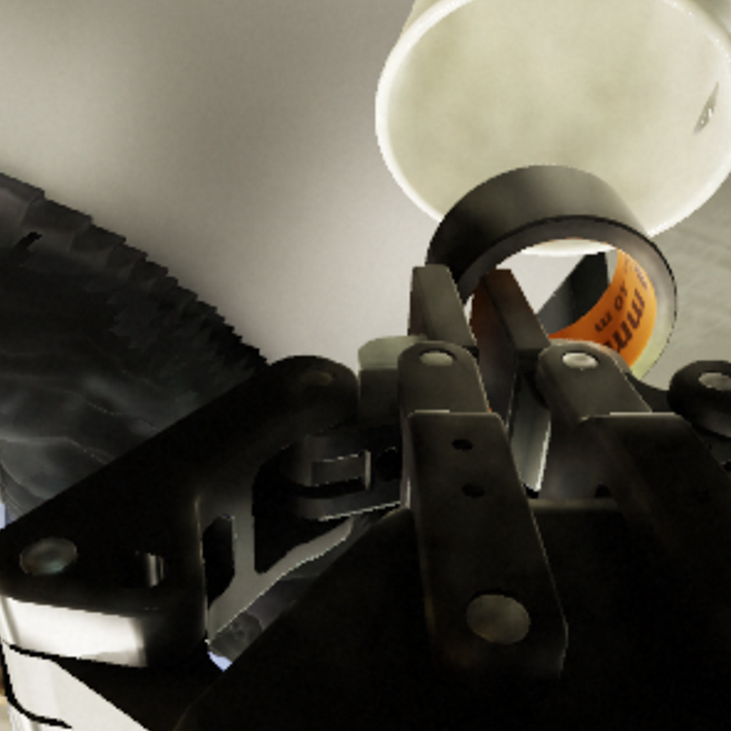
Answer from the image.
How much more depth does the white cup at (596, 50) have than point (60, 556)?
about 0.178 m
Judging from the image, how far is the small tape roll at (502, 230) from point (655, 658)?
about 0.095 m
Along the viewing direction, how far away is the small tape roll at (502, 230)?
about 0.160 m
